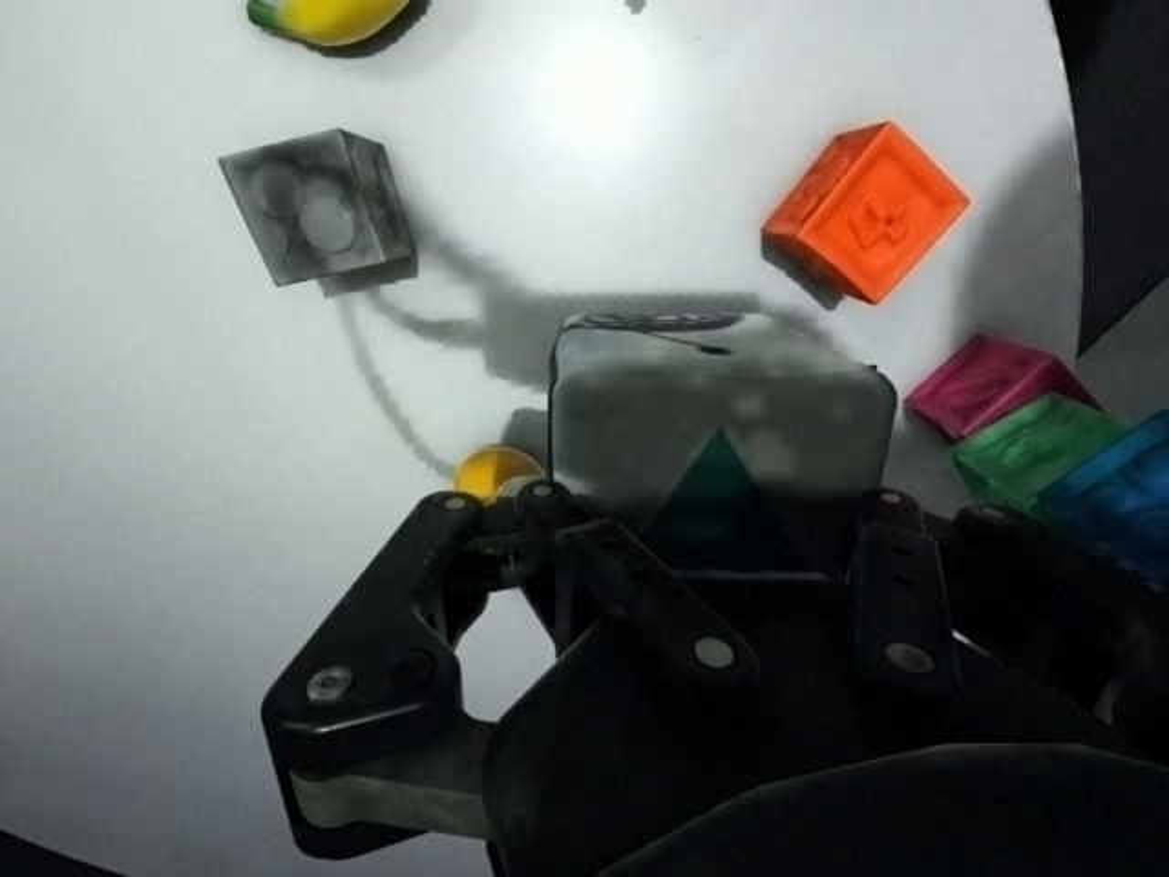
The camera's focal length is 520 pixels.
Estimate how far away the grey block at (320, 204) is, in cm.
24.8
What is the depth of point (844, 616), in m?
0.083
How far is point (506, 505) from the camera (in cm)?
12.0
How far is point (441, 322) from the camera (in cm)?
29.9
